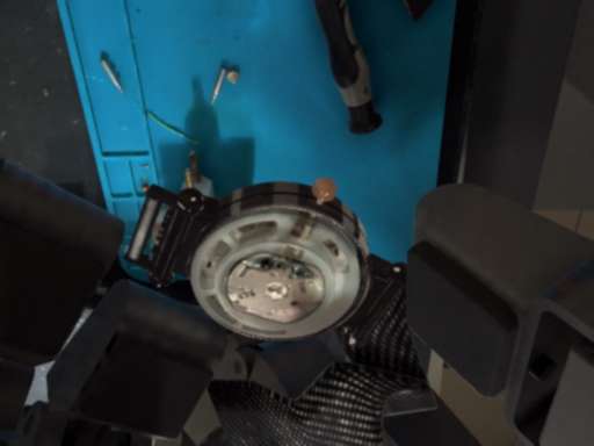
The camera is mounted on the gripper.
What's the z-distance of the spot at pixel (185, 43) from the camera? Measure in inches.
11.9 inches
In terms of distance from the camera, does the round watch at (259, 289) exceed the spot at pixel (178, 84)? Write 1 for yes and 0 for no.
0
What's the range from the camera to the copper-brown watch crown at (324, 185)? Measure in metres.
0.099 metres
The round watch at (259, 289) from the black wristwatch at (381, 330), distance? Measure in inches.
1.3 inches
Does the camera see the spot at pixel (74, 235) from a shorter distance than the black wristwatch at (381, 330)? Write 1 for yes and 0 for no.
1
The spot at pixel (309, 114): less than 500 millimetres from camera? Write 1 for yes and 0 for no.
1
